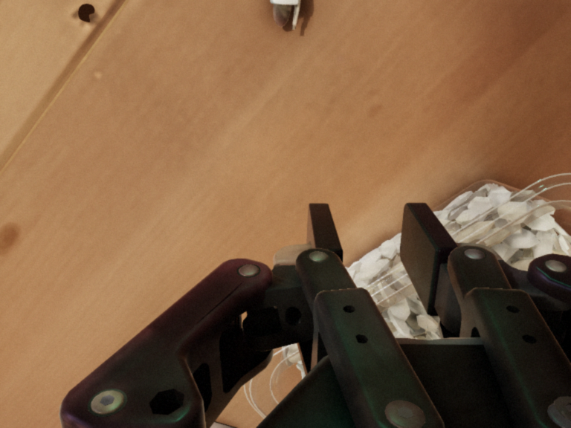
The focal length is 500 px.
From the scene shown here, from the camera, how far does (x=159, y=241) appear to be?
10.61 inches

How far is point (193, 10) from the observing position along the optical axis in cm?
22.6

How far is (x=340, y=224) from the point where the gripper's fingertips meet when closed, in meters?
0.096

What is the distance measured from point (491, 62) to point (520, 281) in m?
0.150

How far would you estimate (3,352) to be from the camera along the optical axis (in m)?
0.294

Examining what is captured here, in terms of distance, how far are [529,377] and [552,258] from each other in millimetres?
55

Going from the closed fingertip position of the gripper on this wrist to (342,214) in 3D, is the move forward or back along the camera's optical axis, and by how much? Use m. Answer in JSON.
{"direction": "forward", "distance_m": 0.094}

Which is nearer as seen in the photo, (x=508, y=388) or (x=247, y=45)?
(x=508, y=388)

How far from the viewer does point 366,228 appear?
0.270 metres

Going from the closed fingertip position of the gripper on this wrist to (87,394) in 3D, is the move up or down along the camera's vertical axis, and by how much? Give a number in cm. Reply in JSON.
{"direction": "down", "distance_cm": 2.5}

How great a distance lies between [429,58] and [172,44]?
12.1 centimetres

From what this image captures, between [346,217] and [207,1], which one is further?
[346,217]

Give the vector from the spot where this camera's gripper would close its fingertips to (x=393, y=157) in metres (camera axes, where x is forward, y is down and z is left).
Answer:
(0.082, -0.034, -0.028)

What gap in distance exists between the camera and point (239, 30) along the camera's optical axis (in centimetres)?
23.0

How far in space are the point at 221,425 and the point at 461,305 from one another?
0.814ft

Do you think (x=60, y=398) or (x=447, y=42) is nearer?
(x=447, y=42)

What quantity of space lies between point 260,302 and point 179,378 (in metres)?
0.035

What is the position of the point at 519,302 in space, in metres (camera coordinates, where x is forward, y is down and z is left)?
(0.100, 0.018, -0.047)

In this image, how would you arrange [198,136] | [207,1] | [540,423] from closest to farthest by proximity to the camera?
[540,423] → [207,1] → [198,136]

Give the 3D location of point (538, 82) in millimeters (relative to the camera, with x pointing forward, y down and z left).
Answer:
(243, -64, -124)

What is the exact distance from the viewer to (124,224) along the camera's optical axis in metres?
0.265

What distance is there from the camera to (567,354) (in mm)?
126

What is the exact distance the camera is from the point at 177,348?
94 millimetres

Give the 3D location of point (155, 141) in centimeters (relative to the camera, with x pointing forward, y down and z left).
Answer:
(24.8, -3.6, 6.5)

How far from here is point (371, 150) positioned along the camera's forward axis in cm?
25.4

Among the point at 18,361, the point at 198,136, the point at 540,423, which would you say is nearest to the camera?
the point at 540,423

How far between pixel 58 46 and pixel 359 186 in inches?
6.29
